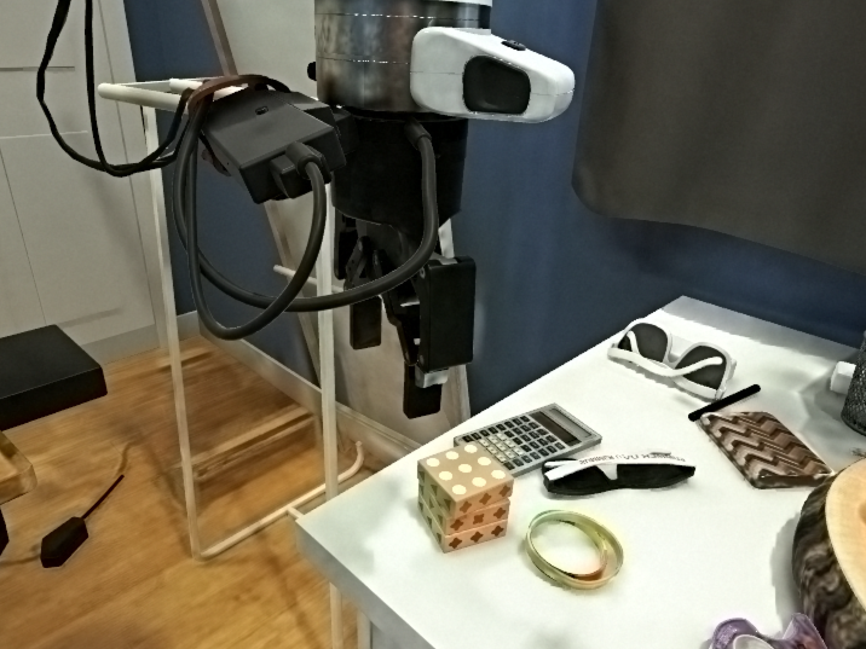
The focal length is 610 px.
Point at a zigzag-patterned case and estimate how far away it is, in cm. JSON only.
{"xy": [787, 457], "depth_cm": 57.9}
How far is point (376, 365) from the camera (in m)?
1.413
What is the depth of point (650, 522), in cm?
51.5
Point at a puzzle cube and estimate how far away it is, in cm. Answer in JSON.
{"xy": [480, 487], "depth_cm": 46.2}
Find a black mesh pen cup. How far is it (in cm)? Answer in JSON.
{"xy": [864, 422], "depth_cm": 65.8}
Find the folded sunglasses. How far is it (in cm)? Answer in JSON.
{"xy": [581, 471], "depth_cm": 56.5}
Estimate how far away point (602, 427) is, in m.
0.640
